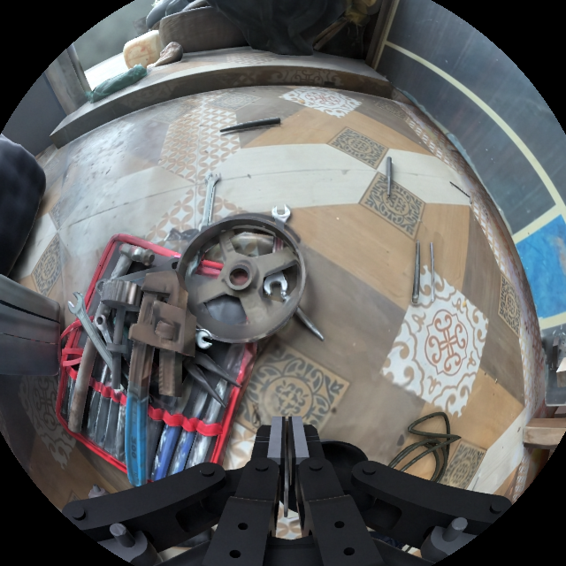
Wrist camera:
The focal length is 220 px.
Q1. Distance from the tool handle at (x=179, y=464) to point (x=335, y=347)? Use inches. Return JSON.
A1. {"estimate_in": 9.3}

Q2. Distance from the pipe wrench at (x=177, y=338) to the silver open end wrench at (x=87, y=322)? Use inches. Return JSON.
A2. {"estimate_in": 5.7}

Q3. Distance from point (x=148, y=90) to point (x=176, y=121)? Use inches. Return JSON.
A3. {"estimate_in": 8.6}

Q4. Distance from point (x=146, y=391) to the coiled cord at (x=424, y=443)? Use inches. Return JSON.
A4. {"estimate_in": 13.8}

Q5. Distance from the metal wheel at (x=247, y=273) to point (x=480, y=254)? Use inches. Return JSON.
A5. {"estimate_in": 17.9}

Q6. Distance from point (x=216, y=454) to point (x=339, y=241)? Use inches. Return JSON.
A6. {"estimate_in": 12.3}

